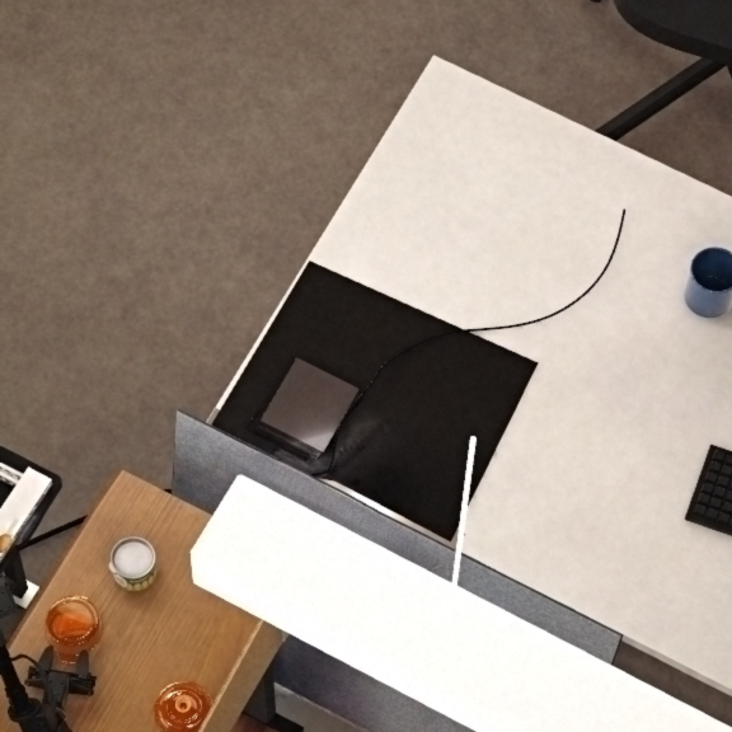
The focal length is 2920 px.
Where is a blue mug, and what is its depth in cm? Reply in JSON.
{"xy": [712, 268], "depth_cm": 457.8}
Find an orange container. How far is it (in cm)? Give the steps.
Location: (81, 632)
Edges: (48, 641), (98, 612)
Span in the image = √((98 − 48)² + (641 − 612)²) = 58 px
Physical span ≈ 8.6 cm
Distance = focal length × physical span ÷ span in the image = 2920 × 8.6 ÷ 58 = 433.0 cm
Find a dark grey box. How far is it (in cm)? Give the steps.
Location: (310, 426)
Edges: (278, 448), (327, 372)
Span in the image = √((327 − 278)² + (448 − 372)²) = 90 px
Physical span ≈ 14.3 cm
Distance = focal length × physical span ÷ span in the image = 2920 × 14.3 ÷ 90 = 464.0 cm
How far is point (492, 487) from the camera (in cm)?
444.5
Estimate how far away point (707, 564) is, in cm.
440.3
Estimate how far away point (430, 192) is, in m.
4.651
